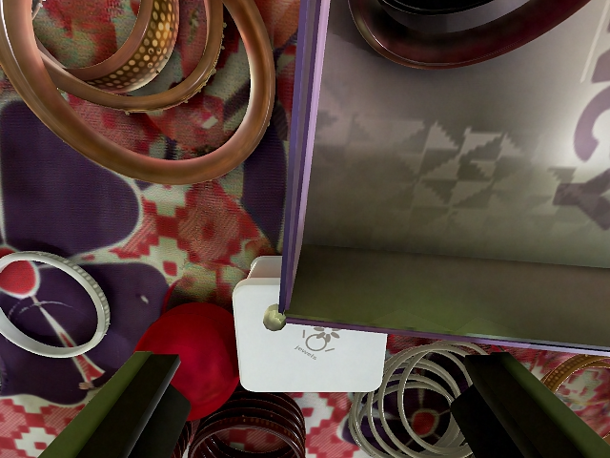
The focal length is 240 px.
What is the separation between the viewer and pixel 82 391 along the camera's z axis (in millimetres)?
151

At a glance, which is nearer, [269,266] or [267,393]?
[269,266]

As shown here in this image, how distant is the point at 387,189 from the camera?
11.1 cm

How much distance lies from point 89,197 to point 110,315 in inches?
2.65

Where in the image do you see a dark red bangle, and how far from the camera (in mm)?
(515, 35), 77 mm

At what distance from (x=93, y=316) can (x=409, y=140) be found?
191mm

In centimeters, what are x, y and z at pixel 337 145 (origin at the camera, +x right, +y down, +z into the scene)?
(1.4, -3.7, 10.6)

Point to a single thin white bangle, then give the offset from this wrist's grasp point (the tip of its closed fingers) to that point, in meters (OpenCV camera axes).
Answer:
[103,305], offset (-0.112, 0.002, 0.046)

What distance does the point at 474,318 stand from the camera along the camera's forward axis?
0.215 ft

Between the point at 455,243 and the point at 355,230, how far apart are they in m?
0.050

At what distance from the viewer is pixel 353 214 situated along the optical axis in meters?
0.114

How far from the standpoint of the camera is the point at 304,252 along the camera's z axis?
105 mm

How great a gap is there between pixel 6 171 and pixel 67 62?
0.064m

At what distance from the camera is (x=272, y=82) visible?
0.086m

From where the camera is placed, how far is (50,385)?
15.0 centimetres

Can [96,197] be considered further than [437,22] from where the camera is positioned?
Yes

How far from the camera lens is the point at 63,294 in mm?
134

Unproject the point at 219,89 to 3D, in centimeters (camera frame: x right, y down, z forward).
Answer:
(-3.7, -6.1, 10.4)
